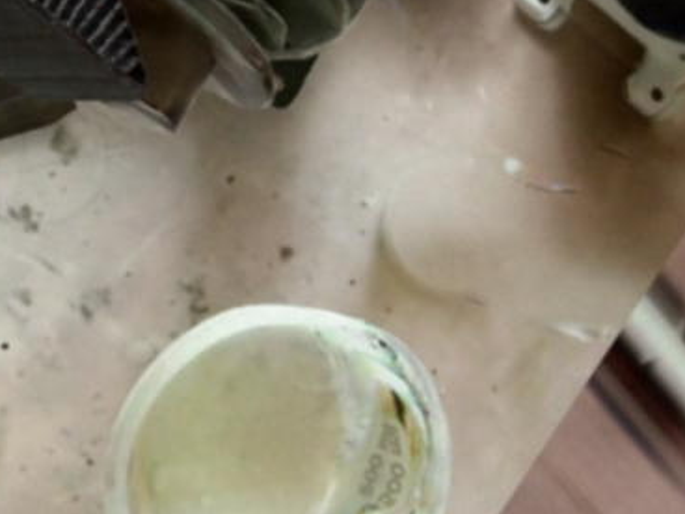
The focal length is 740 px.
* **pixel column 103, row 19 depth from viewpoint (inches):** 6.2
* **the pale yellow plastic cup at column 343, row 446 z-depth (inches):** 10.1
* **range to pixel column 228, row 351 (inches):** 9.9
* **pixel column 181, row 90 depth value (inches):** 10.0
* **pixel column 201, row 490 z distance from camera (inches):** 9.7
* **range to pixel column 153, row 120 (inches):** 10.3
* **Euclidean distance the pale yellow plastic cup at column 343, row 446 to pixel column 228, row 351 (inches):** 2.0
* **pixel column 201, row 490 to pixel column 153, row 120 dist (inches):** 4.9
